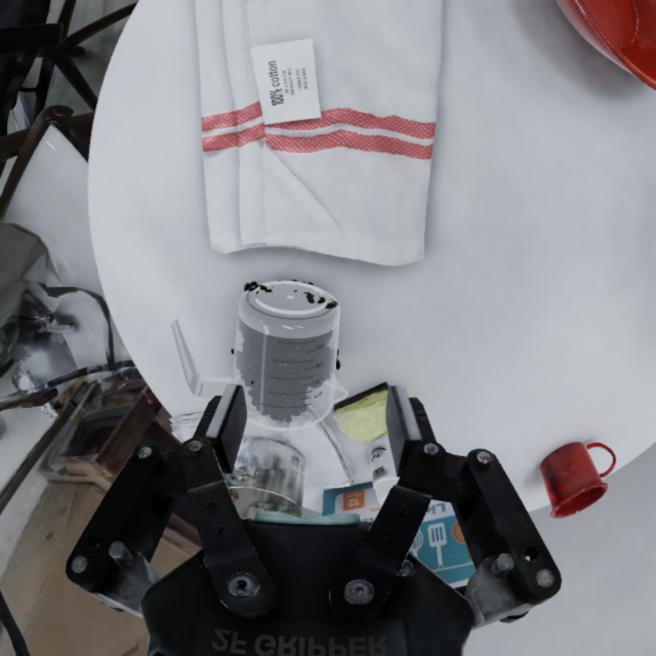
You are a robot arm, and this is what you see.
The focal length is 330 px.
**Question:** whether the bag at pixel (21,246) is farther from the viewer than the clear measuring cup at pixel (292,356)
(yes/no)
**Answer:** yes

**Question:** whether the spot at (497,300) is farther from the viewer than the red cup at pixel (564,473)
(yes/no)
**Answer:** no

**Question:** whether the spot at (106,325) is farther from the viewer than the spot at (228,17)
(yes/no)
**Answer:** yes

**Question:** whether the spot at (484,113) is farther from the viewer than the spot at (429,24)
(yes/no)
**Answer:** yes

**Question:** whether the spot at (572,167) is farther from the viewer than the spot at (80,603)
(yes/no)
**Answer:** no

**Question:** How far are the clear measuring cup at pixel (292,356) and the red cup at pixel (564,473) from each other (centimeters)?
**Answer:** 39.6 centimeters

